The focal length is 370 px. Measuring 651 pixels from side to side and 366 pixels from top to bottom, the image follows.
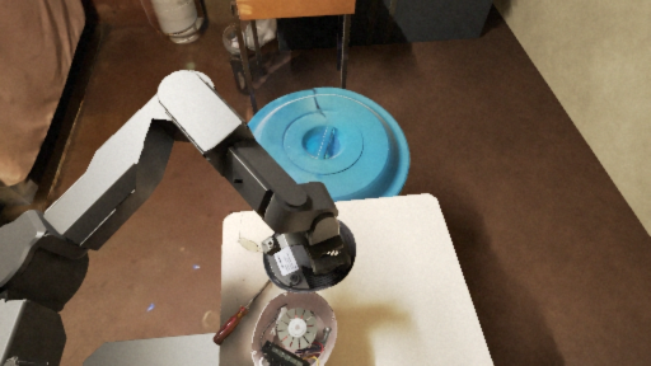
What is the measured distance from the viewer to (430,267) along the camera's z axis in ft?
3.146

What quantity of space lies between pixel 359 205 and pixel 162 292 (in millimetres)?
1203

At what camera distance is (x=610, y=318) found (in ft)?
5.617

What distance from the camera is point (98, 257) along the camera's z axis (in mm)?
1852

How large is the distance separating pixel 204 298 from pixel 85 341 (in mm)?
520

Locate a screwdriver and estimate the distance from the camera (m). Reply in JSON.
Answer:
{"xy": [232, 324], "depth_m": 0.849}

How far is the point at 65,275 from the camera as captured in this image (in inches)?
22.70

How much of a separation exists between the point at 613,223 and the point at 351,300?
184.2 centimetres

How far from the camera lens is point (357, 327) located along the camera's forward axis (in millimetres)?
874

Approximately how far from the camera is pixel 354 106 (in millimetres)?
1293

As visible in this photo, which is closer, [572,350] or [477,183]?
[572,350]

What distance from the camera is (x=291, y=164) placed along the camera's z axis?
3.817ft

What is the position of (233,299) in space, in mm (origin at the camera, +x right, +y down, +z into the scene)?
(-226, 285, 907)

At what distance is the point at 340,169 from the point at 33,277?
2.600ft

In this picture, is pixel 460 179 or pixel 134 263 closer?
pixel 134 263

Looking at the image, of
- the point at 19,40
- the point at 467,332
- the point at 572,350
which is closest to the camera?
the point at 467,332

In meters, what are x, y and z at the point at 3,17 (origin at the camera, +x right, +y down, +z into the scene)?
(-1.494, -0.769, 1.718)

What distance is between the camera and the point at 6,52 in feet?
5.654
